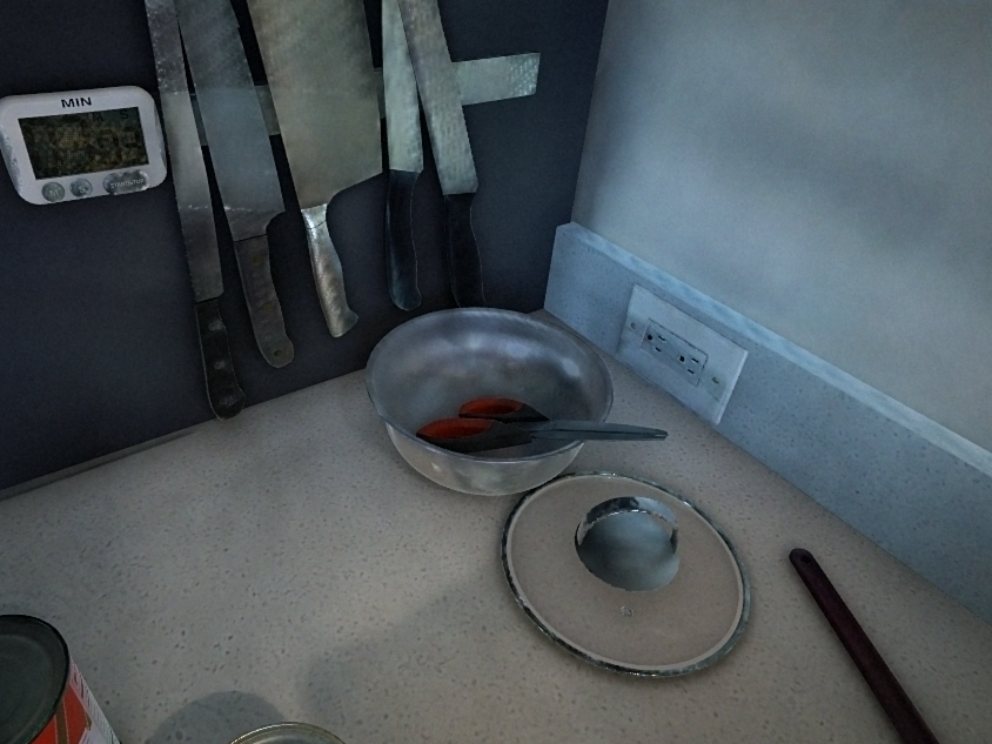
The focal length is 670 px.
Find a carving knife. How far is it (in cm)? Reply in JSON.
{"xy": [403, 252], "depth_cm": 57.4}
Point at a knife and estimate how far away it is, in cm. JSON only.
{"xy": [212, 352], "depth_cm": 52.1}
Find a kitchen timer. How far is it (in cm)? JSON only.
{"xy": [113, 151], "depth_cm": 39.6}
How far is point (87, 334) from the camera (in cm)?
48.4
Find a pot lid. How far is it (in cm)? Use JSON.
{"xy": [574, 550], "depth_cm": 46.4}
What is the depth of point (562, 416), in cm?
58.5
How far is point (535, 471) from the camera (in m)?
0.482
